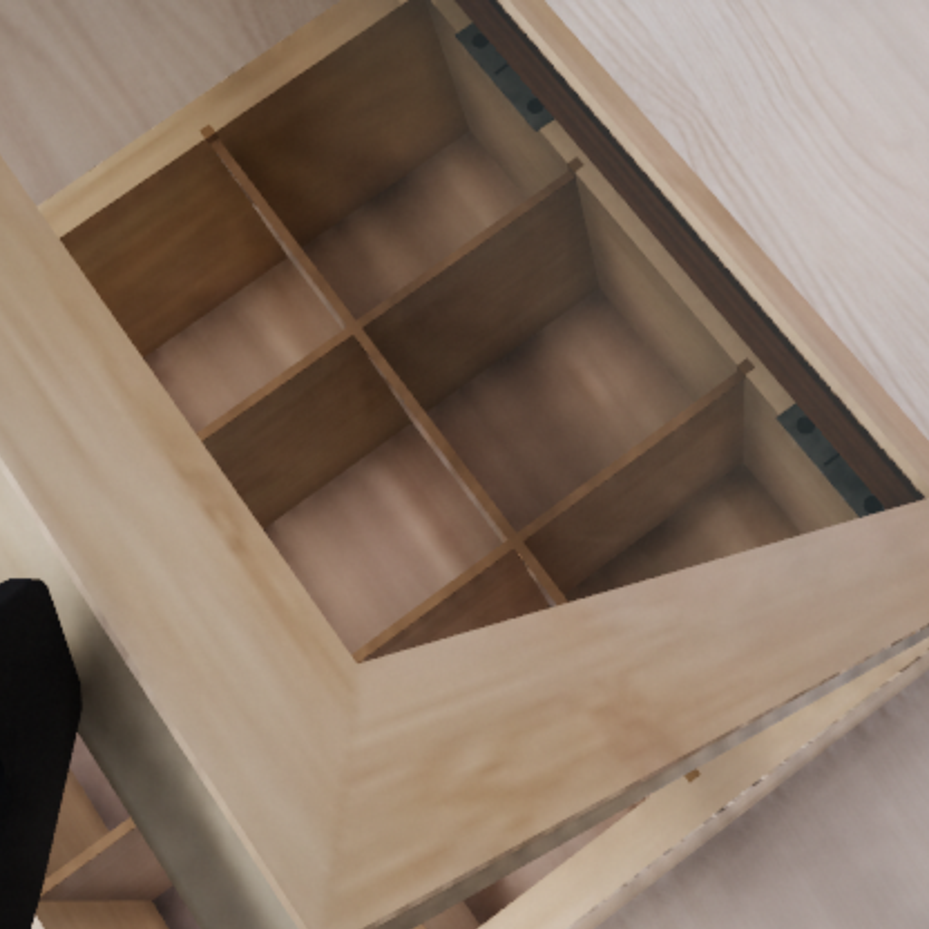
> Along the approach axis only, how far from the fingertips to the point at (720,561) in inches? Tell me briefly.
About 2.8 inches along the axis.
> What's the along-axis gap between the gripper tips and the point at (150,916) in inches? Answer in a sentence.
That'd be 5.6 inches.
> How far forward must the end effector still travel before its fingertips draw level with the point at (914,117) in inches? Tell me briefly.
13.1 inches along the approach axis.
> How far should the hand move laterally to line up with the point at (720,561) in inches? Tell me briefly.
0.5 inches right, roughly.
> Compute the lateral displacement of the point at (150,916) from the center of the fingertips. Give it in inches. Tell me briefly.
Close to 5.1 inches left.
